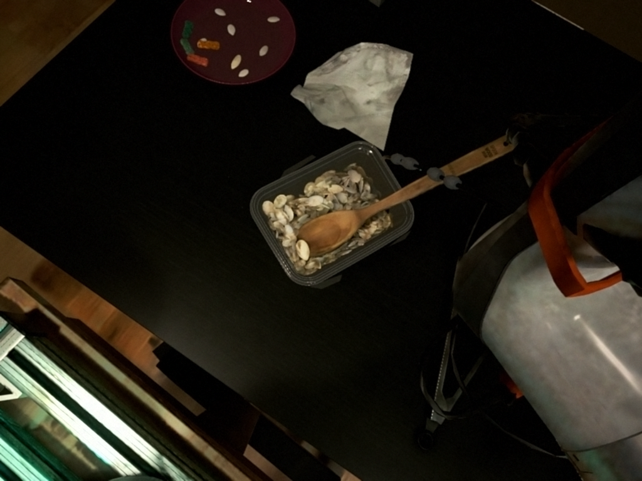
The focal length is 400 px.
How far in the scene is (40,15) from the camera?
141.6cm

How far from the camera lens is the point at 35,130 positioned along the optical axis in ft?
1.83

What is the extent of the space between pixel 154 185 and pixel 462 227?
437mm

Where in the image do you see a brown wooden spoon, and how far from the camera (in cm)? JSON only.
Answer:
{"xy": [317, 235], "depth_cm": 51.8}

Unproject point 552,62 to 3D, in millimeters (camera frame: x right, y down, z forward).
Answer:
(388, -297, 670)

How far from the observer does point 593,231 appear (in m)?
0.11

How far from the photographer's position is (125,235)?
0.53 meters

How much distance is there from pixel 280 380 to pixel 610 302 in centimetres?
39.7

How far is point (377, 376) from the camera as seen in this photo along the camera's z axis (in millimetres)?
510

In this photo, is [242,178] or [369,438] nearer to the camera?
[369,438]

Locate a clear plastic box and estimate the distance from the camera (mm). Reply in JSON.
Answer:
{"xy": [300, 180], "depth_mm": 508}

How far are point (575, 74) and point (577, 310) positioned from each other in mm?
656

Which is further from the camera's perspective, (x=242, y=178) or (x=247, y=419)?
(x=247, y=419)

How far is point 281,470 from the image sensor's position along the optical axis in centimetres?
98.3

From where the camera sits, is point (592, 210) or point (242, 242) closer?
point (592, 210)

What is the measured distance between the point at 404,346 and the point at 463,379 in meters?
0.09

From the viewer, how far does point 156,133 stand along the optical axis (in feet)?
1.88

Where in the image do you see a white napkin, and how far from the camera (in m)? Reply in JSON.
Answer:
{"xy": [368, 89], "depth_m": 0.615}

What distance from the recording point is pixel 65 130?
1.848 feet

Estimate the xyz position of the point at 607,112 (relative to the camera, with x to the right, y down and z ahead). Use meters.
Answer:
(0.467, -0.209, 0.653)
